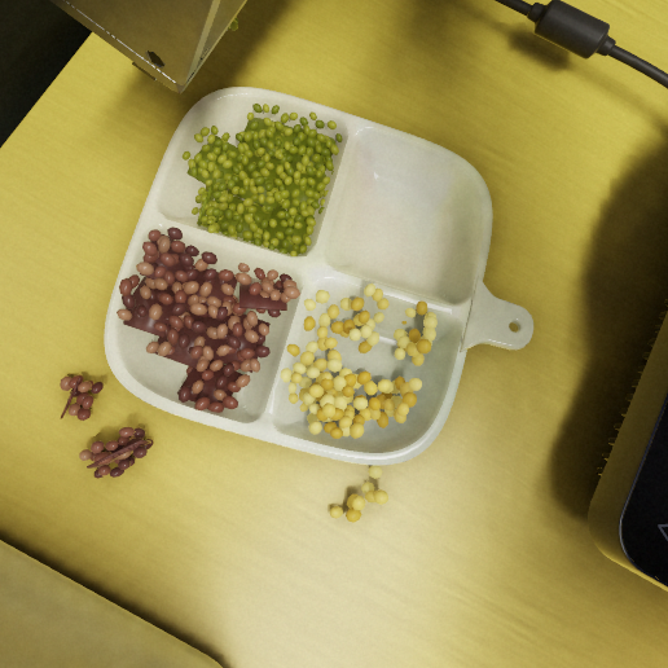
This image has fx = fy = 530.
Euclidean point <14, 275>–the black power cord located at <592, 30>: 12.5 inches
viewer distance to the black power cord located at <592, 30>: 10.5 inches
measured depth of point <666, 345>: 9.6 inches
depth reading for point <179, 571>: 9.8 inches
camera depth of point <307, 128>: 10.5 inches
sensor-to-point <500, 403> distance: 10.8 inches
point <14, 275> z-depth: 10.2 inches
